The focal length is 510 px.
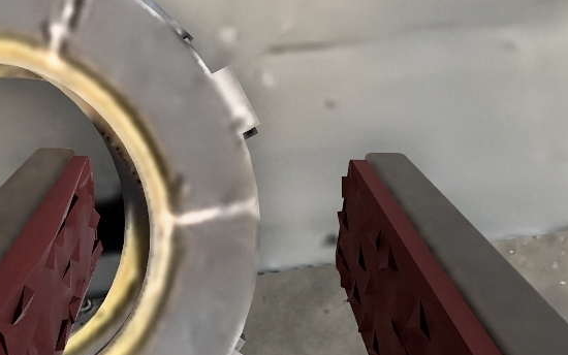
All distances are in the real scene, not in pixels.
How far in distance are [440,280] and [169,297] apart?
0.053 m

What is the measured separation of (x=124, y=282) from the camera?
88 millimetres

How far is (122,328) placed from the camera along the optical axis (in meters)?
0.085

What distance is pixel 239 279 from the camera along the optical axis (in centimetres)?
8.7

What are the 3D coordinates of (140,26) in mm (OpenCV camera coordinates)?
(-24, -25, 81)

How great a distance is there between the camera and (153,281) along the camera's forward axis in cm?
8.5

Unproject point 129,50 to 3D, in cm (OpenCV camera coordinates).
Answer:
(-2.5, -2.1, 8.1)

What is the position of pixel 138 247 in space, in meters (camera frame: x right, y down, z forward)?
(-0.026, 0.012, 0.088)

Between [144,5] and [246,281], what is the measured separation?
1.93 inches

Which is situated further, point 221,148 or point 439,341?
point 221,148

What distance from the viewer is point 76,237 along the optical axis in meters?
0.058

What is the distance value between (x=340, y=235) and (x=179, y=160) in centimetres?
2.9

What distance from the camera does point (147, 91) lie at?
8.2 centimetres

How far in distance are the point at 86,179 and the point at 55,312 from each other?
18 mm

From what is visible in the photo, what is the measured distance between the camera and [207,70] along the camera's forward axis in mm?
84

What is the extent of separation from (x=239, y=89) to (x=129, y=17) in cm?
2.2

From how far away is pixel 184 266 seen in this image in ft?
0.282

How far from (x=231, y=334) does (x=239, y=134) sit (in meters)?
0.034

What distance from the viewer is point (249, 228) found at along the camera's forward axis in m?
0.087

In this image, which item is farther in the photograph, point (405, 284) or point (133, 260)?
point (133, 260)

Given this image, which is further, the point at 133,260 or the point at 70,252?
the point at 133,260
